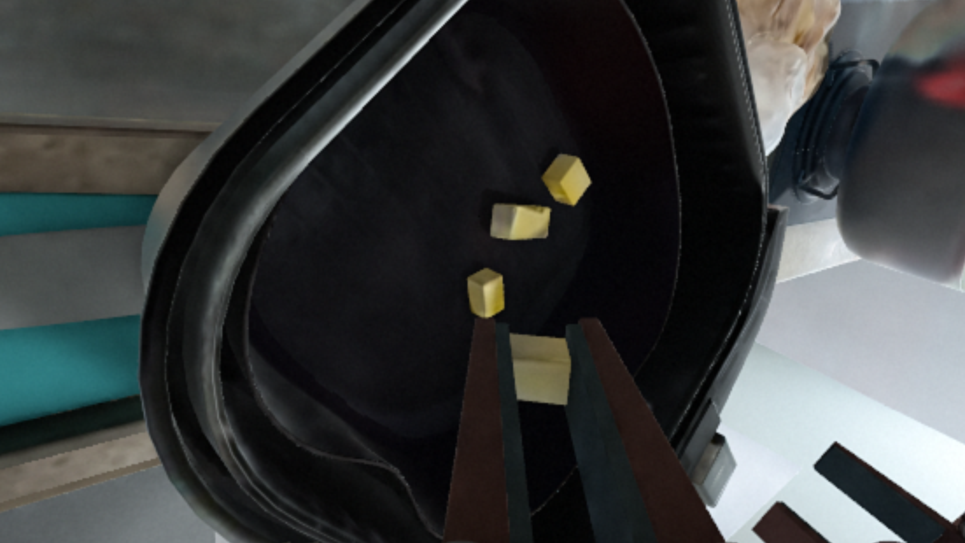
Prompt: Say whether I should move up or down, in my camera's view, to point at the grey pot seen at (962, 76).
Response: up

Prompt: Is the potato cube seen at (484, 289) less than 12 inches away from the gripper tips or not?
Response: yes

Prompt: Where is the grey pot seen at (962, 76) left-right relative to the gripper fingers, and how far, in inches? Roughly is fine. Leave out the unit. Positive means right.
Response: +13

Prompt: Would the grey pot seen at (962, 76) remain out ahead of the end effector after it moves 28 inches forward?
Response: no

